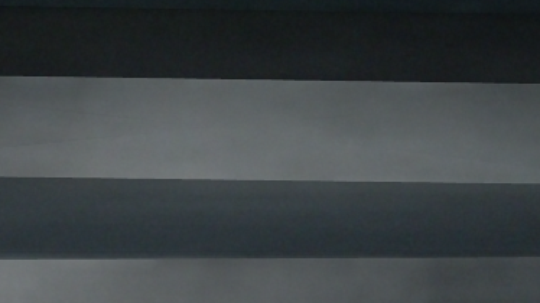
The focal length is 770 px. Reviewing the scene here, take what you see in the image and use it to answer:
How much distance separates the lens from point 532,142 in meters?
0.180

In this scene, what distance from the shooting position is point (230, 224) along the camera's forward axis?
0.088m

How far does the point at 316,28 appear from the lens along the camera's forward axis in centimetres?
15.2

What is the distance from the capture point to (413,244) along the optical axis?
0.066 meters

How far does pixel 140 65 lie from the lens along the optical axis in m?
0.183

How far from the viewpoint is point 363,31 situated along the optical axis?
0.153 meters

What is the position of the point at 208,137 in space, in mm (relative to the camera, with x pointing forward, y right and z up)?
(188, -14, 3)

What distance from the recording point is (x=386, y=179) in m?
0.182

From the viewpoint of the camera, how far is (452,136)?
0.598ft

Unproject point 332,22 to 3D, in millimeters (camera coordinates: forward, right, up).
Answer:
(149, 12, 25)

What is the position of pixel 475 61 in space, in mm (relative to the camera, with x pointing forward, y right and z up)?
(168, 46, 20)

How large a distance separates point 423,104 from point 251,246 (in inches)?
4.92

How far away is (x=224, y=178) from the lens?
186 millimetres
